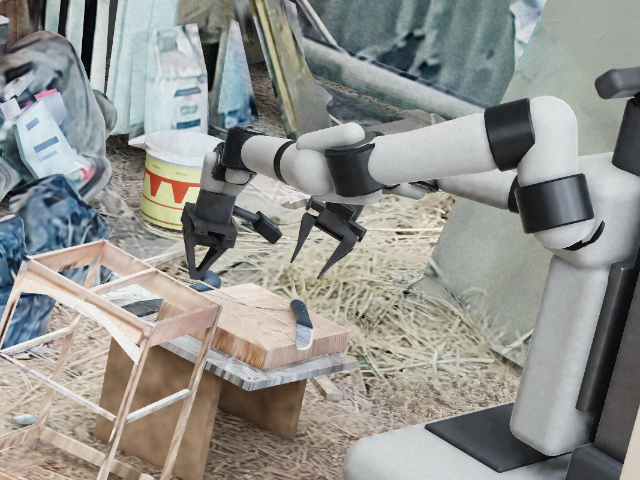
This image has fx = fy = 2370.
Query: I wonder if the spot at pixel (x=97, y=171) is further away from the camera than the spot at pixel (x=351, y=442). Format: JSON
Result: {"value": true}
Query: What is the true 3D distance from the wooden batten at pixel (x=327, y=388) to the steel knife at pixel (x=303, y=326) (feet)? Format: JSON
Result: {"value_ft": 1}
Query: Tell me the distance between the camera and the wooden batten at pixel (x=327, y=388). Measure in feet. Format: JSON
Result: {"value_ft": 13}
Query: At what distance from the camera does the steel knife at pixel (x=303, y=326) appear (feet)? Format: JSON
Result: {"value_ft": 12}
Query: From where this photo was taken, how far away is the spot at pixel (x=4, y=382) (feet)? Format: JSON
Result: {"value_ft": 12}
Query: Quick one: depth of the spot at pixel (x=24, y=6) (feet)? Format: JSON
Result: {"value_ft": 16}
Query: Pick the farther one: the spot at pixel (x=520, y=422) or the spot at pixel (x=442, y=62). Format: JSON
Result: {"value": "spot at pixel (x=442, y=62)"}
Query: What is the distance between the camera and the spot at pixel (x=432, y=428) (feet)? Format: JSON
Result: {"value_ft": 11}
